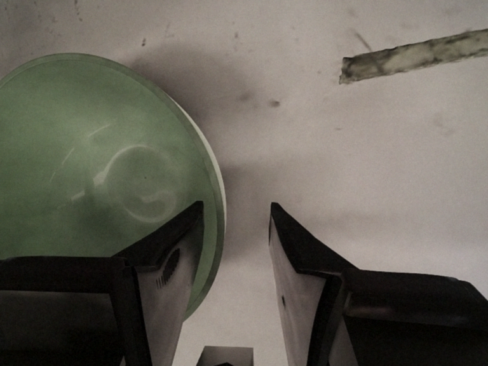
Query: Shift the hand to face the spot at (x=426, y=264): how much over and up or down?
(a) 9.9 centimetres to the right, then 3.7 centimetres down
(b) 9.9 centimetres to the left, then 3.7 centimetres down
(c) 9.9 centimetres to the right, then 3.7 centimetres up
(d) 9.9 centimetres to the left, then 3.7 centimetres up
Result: (a) 9.9 centimetres to the right, then 3.7 centimetres down
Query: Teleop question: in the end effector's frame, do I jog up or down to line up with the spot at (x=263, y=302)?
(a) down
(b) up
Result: (a) down
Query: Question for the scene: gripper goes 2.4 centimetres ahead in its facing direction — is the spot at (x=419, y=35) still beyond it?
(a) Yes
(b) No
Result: (a) Yes
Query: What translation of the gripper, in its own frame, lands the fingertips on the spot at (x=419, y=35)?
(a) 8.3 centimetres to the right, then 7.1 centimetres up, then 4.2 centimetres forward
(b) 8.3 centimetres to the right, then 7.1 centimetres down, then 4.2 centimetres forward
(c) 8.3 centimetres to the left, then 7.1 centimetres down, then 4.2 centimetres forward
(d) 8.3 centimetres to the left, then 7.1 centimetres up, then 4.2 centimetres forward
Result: (a) 8.3 centimetres to the right, then 7.1 centimetres up, then 4.2 centimetres forward
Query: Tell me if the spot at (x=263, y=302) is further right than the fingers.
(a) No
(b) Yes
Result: (b) Yes
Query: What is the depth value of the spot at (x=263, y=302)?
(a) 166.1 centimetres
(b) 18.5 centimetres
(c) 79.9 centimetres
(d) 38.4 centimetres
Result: (b) 18.5 centimetres
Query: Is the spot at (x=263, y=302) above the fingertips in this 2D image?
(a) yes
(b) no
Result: (b) no
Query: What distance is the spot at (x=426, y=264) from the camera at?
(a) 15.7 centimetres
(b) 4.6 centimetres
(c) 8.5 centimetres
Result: (a) 15.7 centimetres
